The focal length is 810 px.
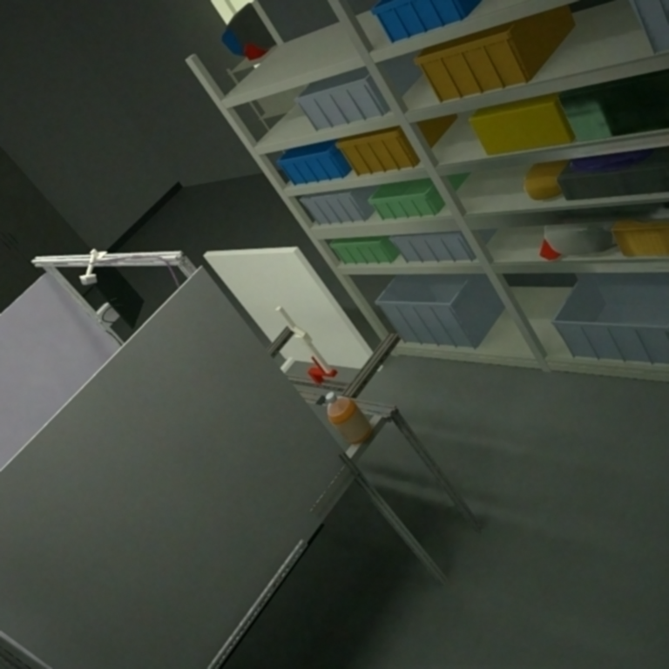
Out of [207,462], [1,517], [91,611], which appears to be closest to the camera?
[1,517]

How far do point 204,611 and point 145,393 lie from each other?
0.748m

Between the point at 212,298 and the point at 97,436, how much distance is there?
0.531 meters

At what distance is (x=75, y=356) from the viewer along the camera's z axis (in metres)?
3.494

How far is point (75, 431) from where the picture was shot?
7.315 feet

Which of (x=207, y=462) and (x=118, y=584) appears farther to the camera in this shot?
(x=207, y=462)

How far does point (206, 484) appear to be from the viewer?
2521 mm

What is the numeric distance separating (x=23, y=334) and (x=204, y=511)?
1.327m

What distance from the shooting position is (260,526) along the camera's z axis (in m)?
2.672

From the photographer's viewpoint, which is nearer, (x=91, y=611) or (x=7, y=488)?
(x=7, y=488)

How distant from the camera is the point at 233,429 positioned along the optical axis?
8.409 ft

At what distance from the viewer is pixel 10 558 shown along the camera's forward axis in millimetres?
2151

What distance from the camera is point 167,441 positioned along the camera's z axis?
241.6cm

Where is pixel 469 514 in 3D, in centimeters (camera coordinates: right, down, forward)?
(55.8, 74.0, 332.8)

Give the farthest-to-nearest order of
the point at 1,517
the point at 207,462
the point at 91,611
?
the point at 207,462
the point at 91,611
the point at 1,517

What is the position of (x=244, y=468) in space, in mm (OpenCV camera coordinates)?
(-291, 431, 2607)

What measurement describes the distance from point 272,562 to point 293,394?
571mm

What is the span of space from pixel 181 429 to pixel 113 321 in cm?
127.7

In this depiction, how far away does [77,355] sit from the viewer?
3.499 m

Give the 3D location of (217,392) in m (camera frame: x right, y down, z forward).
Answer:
(-0.364, 0.180, 2.511)

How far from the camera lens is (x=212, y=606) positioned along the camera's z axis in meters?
2.578

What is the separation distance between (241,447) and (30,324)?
1.301m

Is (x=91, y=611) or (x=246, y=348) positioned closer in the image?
(x=91, y=611)
